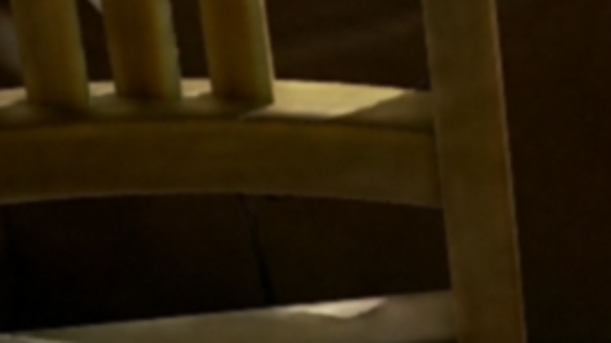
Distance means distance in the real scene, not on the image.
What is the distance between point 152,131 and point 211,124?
0.030 metres

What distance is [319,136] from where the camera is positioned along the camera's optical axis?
224.4cm

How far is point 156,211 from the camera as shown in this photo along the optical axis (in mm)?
2948

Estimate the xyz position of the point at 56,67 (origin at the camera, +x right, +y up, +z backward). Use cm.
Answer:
(-11.9, 5.0, -224.9)

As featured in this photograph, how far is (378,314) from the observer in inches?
91.35

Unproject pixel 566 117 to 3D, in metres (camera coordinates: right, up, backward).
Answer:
(0.155, 0.032, -2.800)

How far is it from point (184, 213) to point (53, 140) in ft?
2.237

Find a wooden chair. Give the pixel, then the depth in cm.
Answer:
[282,149], 225.5 cm

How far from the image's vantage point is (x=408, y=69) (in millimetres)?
2807

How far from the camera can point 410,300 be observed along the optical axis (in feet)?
7.626

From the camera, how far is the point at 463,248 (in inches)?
88.87

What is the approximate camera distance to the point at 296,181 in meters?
2.269

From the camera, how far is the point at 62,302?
303.0 cm
